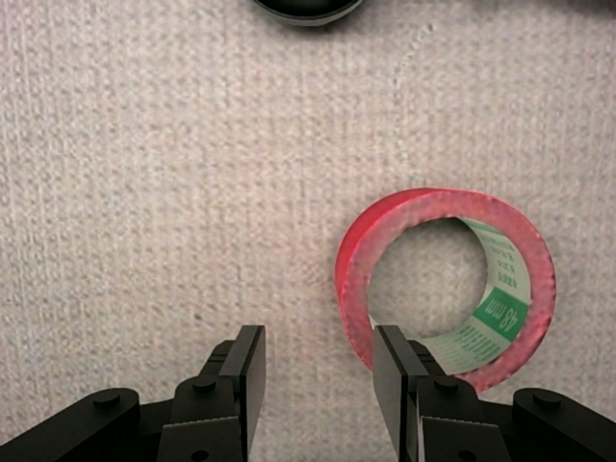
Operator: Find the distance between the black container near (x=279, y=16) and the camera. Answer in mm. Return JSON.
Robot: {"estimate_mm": 207}
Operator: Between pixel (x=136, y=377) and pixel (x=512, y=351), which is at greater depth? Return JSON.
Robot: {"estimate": "pixel (x=136, y=377)"}
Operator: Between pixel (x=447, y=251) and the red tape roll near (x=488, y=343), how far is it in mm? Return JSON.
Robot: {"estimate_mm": 53}
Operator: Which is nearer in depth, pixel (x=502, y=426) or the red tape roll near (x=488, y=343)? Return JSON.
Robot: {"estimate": "pixel (x=502, y=426)"}
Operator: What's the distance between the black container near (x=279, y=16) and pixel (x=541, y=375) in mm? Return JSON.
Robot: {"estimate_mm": 247}
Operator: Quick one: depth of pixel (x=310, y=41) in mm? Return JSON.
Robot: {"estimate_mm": 223}
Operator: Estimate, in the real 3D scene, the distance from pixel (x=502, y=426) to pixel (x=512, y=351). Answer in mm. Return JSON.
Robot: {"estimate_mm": 128}
